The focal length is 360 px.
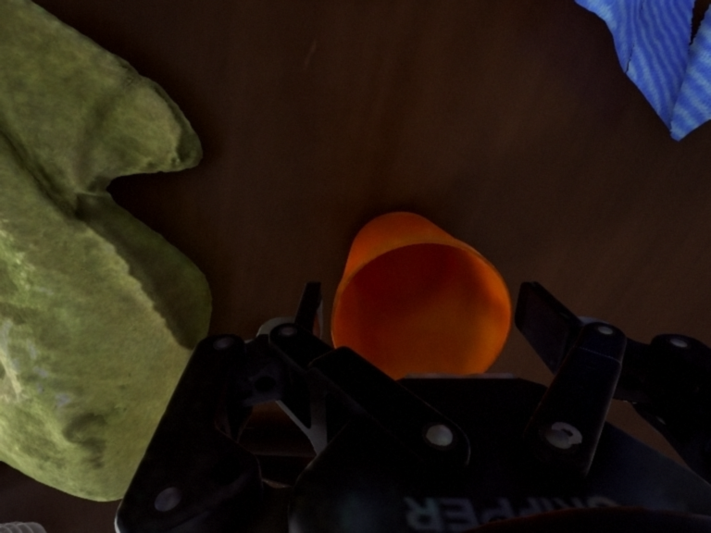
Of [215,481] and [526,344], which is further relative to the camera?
[526,344]

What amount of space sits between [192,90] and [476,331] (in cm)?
19.5

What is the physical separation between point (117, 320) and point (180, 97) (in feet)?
0.40

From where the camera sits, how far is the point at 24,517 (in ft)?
1.04

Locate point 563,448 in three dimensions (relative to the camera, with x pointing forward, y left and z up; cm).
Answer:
(6.9, -3.9, -3.5)

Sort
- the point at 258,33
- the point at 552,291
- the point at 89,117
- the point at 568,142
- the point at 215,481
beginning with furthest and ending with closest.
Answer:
the point at 552,291 > the point at 568,142 > the point at 258,33 > the point at 89,117 > the point at 215,481

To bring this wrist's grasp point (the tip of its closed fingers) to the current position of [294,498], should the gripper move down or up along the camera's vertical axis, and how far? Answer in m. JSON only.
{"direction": "down", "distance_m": 0.034}

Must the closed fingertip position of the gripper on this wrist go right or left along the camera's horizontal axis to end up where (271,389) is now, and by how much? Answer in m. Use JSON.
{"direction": "left", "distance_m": 0.054}

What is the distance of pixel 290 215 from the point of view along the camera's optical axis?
0.22m

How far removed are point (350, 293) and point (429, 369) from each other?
59 millimetres

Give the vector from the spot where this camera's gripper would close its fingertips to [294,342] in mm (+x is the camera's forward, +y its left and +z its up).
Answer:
(-65, 46, -13)

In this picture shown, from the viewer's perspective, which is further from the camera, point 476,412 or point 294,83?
point 294,83

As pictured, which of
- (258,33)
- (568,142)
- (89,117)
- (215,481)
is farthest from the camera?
(568,142)

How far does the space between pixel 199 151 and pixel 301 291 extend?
0.338 ft

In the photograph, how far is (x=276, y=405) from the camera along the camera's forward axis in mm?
275

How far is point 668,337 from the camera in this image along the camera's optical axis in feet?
0.36

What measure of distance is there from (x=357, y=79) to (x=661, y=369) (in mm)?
181

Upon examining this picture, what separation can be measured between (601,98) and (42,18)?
267 millimetres

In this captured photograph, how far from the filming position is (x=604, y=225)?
226 mm

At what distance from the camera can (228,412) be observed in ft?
0.36

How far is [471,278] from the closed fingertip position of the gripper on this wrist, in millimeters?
36

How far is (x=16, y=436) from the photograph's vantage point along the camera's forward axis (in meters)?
0.17

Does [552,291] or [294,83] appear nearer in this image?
[294,83]

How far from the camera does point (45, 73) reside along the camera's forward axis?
15.0 centimetres

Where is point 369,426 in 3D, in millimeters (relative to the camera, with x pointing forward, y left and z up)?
(79, -3, -35)

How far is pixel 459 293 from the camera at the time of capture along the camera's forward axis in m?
0.20

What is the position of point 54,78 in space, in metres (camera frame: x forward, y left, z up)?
(0.152, 0.126, 0.079)
